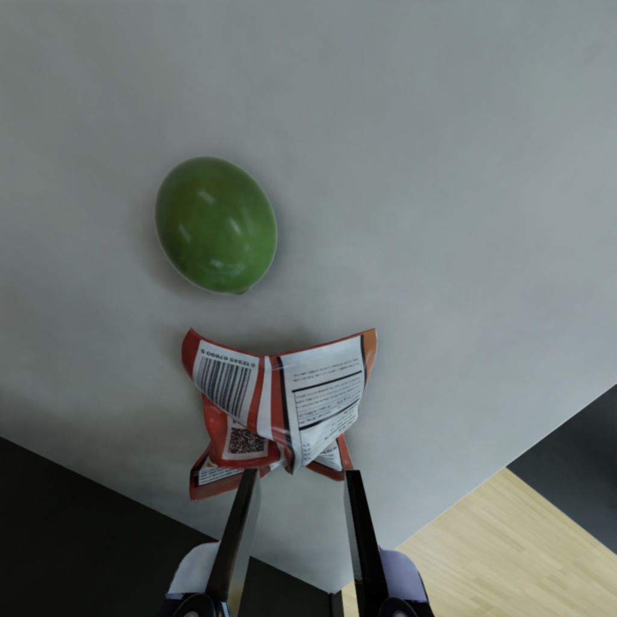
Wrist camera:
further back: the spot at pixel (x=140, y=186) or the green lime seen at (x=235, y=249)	spot at pixel (x=140, y=186)
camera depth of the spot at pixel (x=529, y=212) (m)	0.133
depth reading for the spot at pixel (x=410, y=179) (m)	0.127
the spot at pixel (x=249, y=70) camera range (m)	0.112
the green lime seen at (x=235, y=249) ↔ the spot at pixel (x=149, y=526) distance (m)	0.270
